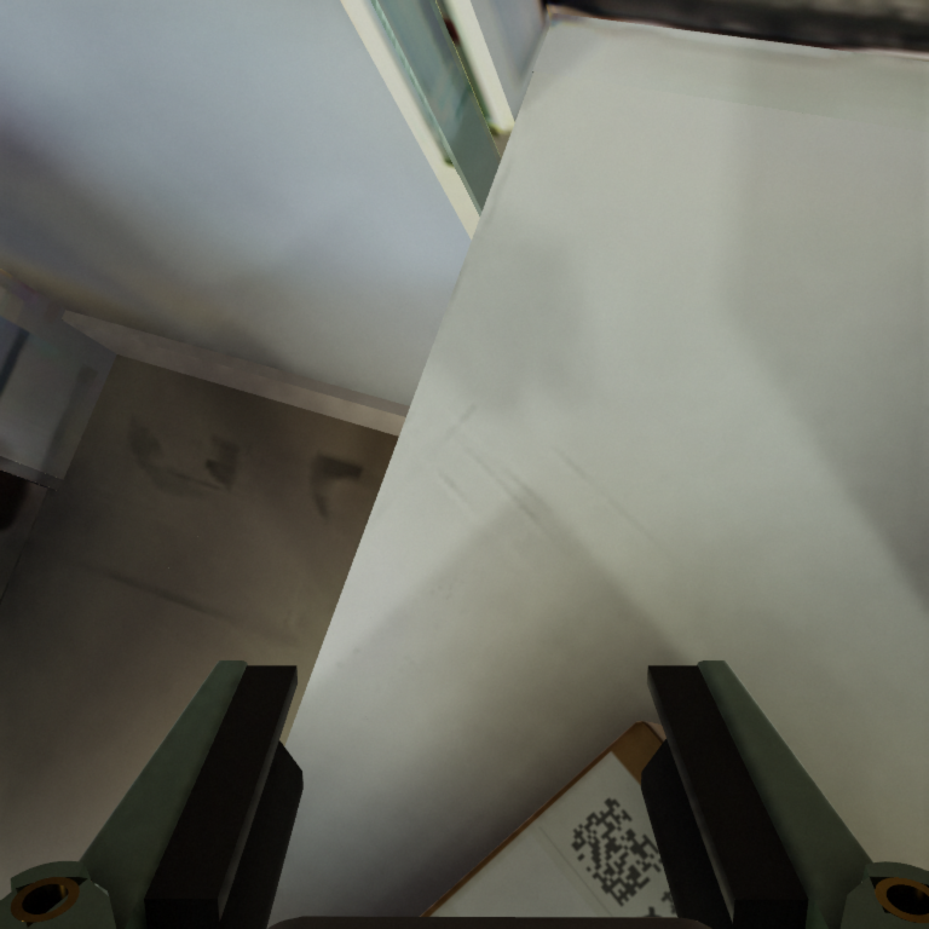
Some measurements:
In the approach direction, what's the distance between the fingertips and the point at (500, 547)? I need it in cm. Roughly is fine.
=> About 11 centimeters.
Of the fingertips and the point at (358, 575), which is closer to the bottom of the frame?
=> The fingertips are closer to the bottom edge than the point at (358, 575).
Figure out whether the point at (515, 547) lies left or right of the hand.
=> Going by the photo, right.
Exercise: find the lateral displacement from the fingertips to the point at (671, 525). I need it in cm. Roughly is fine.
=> Something like 5 centimeters to the right.
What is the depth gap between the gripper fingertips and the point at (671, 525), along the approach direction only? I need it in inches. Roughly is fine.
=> Around 4 inches to go.
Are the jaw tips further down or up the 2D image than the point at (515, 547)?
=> In the 2D image, the jaw tips appear further down.
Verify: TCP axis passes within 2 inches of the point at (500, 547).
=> Yes.
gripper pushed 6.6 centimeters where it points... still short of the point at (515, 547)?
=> Yes.
